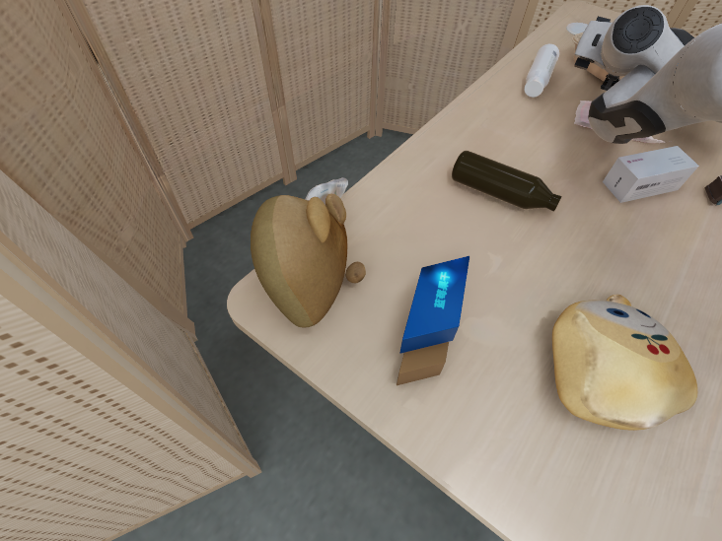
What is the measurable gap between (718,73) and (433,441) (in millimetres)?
522

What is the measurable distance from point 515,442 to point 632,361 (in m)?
0.18

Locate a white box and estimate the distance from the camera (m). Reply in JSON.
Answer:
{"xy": [631, 173], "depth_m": 0.755}

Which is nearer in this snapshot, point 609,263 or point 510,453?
point 510,453

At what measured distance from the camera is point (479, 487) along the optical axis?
1.704 feet

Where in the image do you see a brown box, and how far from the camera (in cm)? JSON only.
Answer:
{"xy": [418, 367], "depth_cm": 55.8}

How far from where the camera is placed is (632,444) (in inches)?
21.58

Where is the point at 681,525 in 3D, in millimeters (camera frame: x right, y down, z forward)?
(382, 305, 497)

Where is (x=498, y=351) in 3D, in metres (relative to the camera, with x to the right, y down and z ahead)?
(0.206, 0.121, 0.622)

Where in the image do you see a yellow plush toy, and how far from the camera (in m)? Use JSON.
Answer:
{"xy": [640, 381], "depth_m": 0.523}

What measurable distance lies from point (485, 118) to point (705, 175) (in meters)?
0.45

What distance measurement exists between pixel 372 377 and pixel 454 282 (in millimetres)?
179

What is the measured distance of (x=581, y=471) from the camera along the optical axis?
20.86 inches

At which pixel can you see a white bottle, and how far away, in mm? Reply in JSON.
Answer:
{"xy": [545, 59], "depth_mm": 986}

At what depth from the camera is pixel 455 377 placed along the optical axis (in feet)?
1.97

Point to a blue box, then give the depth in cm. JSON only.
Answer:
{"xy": [433, 294], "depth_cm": 57.1}

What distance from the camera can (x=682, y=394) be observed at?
537 millimetres

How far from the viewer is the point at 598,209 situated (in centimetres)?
78.5

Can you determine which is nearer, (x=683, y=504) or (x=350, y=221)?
(x=683, y=504)

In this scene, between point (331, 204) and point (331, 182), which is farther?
point (331, 182)

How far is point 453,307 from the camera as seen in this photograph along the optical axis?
0.56 metres

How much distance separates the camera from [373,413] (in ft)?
1.87
